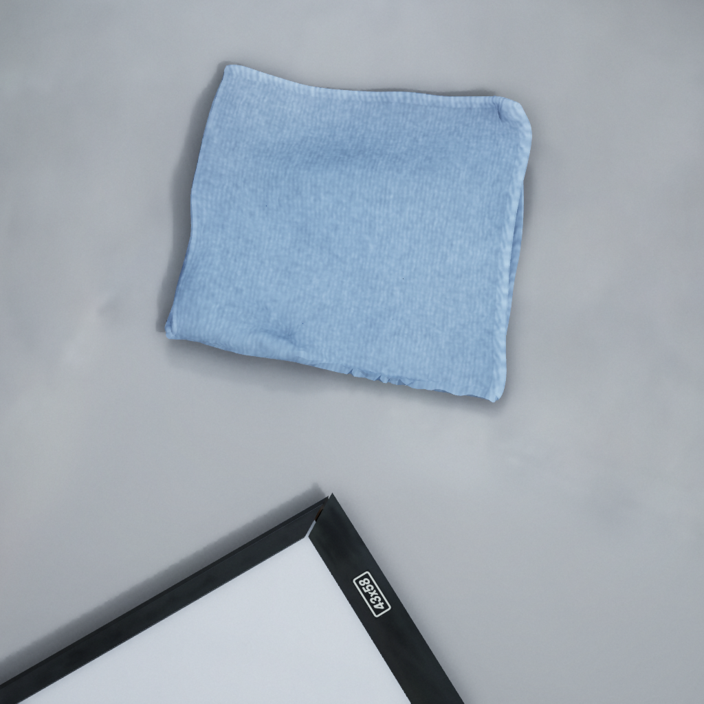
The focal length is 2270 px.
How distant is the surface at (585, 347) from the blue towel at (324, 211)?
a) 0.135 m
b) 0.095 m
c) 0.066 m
a
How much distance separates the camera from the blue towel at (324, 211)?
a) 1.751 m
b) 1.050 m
b
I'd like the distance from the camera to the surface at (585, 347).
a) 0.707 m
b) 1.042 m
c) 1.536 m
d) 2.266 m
b
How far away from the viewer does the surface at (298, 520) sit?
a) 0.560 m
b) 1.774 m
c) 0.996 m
c
